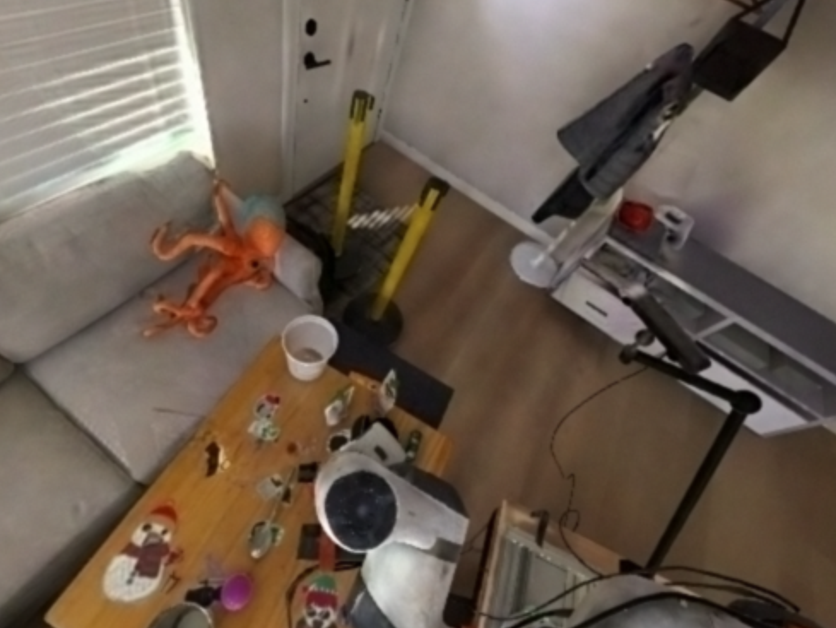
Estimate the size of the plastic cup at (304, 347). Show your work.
Physical size: about 14.0 cm
Edges: (290, 371), (323, 318)
Size in pixels = sqrt((323 - 290)^2 + (371 - 318)^2) = 62 px
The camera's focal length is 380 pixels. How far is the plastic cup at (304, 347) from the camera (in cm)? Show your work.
Depth = focal length * physical size / size in pixels = 380 * 14.0 / 62 = 85.8 cm
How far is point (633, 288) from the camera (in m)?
0.711
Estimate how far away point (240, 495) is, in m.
0.748
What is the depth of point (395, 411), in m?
0.908
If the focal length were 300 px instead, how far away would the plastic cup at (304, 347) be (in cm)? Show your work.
Depth = focal length * physical size / size in pixels = 300 * 14.0 / 62 = 67.7 cm
